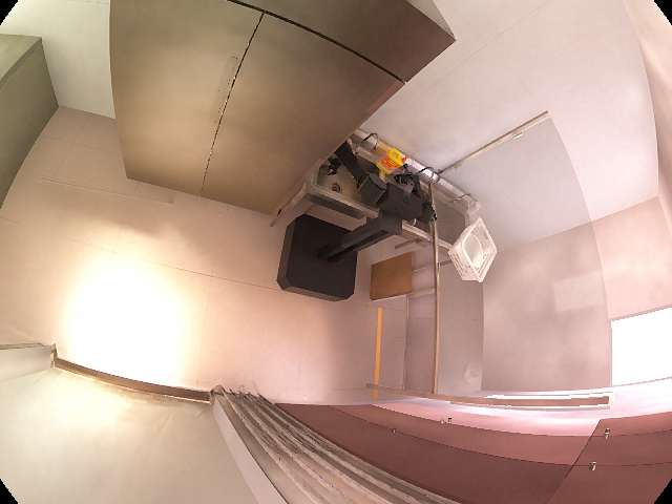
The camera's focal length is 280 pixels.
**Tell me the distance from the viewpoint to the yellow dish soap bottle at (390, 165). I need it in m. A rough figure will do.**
approximately 2.0 m

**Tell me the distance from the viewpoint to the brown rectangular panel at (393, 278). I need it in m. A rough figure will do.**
approximately 2.5 m

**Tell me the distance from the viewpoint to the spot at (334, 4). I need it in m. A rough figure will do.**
approximately 0.7 m

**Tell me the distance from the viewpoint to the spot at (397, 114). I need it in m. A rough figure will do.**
approximately 1.7 m

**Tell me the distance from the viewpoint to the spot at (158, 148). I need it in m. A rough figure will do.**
approximately 1.3 m

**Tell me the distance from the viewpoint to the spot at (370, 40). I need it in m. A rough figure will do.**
approximately 0.8 m

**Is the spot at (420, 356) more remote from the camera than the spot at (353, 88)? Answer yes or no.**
yes

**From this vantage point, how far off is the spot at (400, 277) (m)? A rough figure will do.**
approximately 2.4 m

